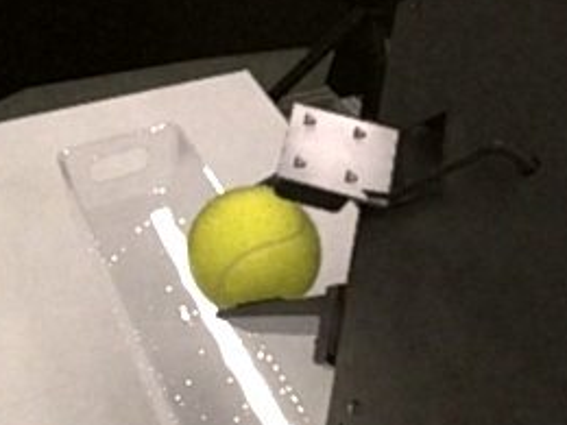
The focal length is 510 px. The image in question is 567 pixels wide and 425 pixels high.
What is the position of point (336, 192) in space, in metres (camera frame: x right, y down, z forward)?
(0.014, -0.006, 0.160)

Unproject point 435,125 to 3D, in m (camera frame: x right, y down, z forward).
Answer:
(0.041, -0.025, 0.161)

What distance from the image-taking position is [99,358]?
0.33 metres

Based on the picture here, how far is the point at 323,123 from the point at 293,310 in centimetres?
7.2

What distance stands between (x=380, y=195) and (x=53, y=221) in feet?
1.07

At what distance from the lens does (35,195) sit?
41.0cm

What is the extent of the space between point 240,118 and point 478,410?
0.45m

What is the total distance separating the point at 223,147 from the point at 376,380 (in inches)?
15.15

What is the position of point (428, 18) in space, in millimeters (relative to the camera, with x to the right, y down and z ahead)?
(47, -67, 192)

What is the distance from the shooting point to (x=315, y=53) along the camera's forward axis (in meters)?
1.61

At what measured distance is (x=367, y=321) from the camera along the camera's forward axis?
0.493ft

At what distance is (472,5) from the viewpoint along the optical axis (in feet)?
0.58

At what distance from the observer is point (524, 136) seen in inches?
5.42

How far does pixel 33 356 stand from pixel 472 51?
1.023ft

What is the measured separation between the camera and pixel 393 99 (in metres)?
0.19

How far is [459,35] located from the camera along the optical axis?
0.17m

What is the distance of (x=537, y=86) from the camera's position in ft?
0.46
